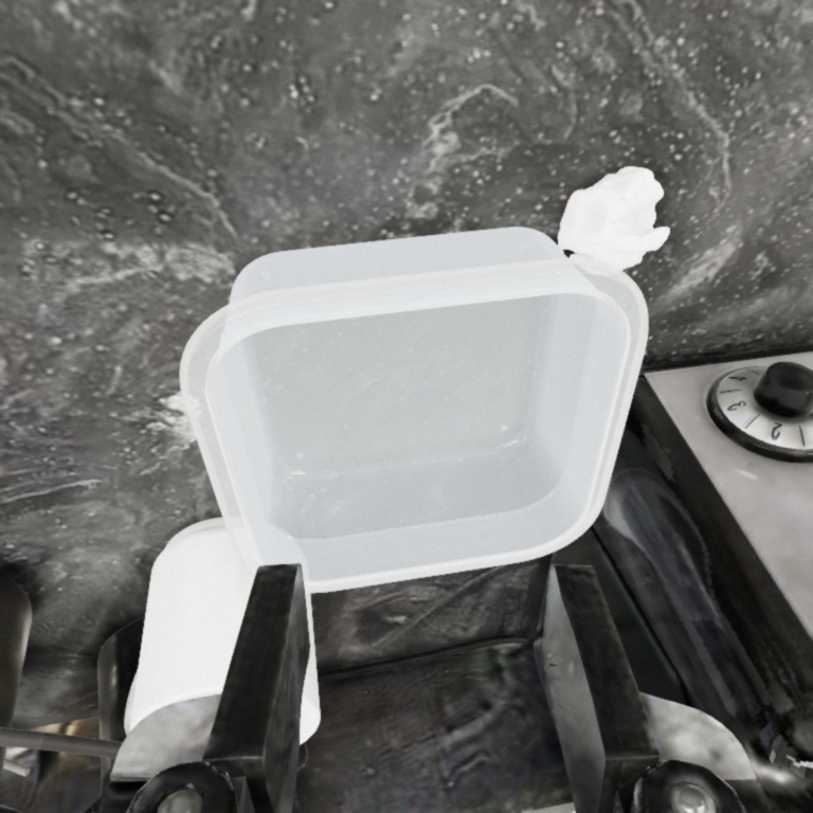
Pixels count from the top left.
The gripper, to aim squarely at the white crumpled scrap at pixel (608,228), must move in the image up.
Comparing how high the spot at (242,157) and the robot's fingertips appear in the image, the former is higher.
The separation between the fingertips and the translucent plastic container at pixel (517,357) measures 18.7 centimeters.
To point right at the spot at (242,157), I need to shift 5.6 centimeters left and 5.5 centimeters up.
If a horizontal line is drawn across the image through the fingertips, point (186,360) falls above it.
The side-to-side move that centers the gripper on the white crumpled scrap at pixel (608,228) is 6.6 centimeters right.
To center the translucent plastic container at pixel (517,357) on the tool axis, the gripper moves 4.4 centimeters right and 3.1 centimeters down.
